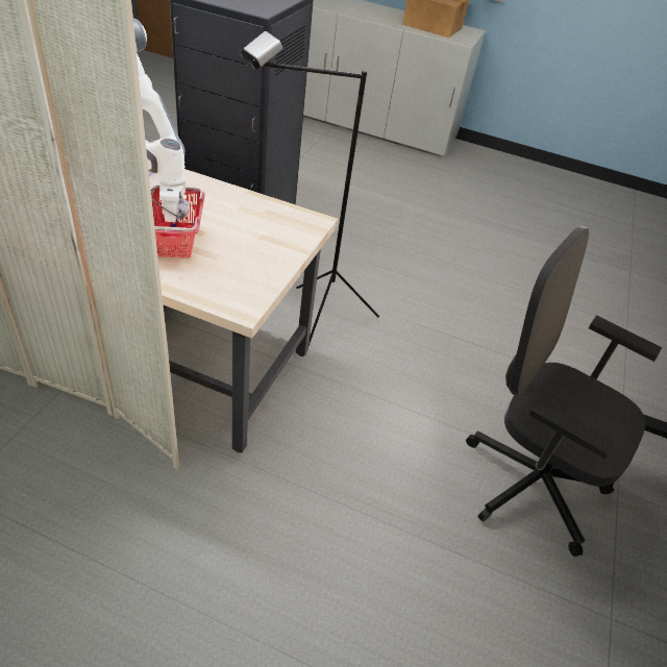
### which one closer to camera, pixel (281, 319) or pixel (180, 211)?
pixel (180, 211)

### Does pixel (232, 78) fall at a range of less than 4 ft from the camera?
no

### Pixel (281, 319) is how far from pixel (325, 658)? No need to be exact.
5 ft

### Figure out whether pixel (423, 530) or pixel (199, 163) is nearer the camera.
pixel (423, 530)

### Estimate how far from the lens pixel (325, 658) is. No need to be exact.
7 ft

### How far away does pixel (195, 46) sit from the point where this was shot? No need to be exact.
8 ft

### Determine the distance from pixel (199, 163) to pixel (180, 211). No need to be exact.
3 ft

